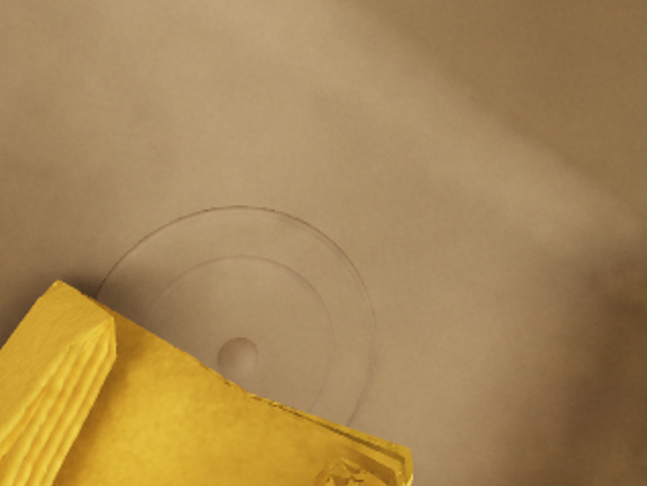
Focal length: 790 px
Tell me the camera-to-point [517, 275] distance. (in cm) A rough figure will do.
~17 cm
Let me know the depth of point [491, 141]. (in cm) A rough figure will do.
~16 cm
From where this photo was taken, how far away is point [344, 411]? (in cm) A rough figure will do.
~16 cm
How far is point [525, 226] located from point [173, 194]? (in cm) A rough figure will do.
~8 cm
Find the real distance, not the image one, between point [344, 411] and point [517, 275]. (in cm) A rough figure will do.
~5 cm
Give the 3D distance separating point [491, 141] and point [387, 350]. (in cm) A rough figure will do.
~5 cm
